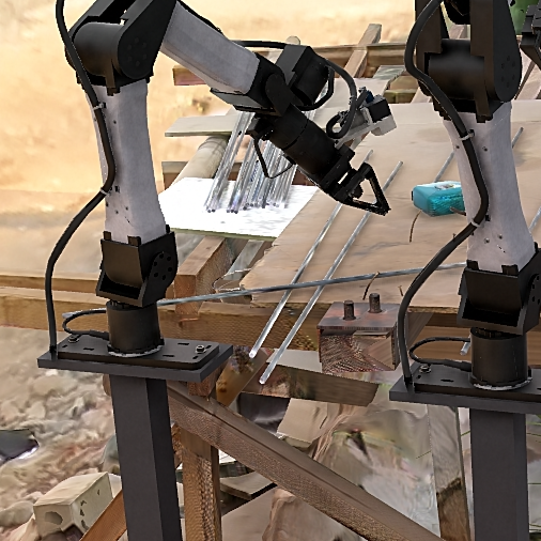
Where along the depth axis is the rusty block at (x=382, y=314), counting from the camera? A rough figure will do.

7 feet

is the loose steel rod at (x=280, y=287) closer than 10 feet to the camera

Yes

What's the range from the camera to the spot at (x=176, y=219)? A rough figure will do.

8 feet

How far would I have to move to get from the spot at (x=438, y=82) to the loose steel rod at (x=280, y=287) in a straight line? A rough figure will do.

2 feet

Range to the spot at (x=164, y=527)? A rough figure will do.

7 feet

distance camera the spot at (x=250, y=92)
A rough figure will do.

7 feet

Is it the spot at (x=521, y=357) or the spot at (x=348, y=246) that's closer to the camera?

The spot at (x=521, y=357)

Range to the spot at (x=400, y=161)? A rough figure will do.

9 feet

